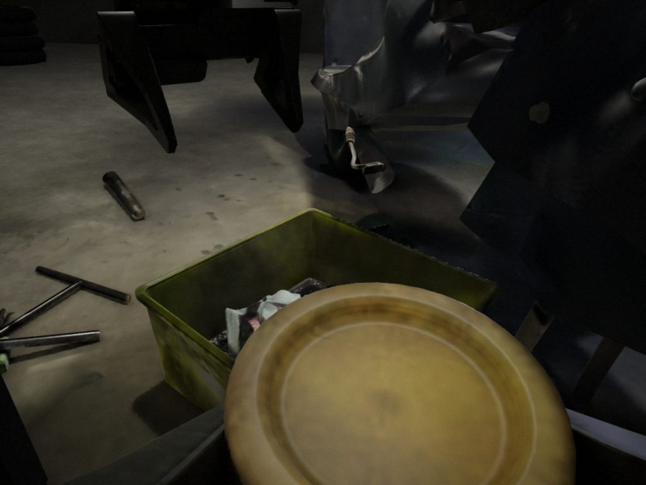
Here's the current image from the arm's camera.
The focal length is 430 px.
Q: Can you measure the dark bar at (111,184) to pixel (602,352)? Reply in plain English.
A: Close to 1168 millimeters.
Q: I'm checking: the dark bar at (111,184) further than 790 millimeters from the camera? Return a boolean.
A: True
Q: please estimate depth for pixel (582,350)
Reply in plain English.
A: Roughly 729 millimeters from the viewpoint.
Q: Compute the norm of the vector from pixel (123,35) to pixel (87,160). Reply in plain English.
A: 1346 millimeters or so.
Q: how much farther is pixel (87,160) compared to pixel (49,255)
Reply in plain English.
A: Estimated 511 millimeters.
Q: Who's farther from the camera here, pixel (27,398) or pixel (123,35)? Reply in plain English.
A: That would be pixel (27,398).
Q: What distance is pixel (121,22) from the camera at? Reply in plain English.
A: Roughly 246 millimeters from the viewpoint.
Q: Quick one: depth of pixel (602,352)? Reply in plain English.
A: 537 millimeters, roughly.
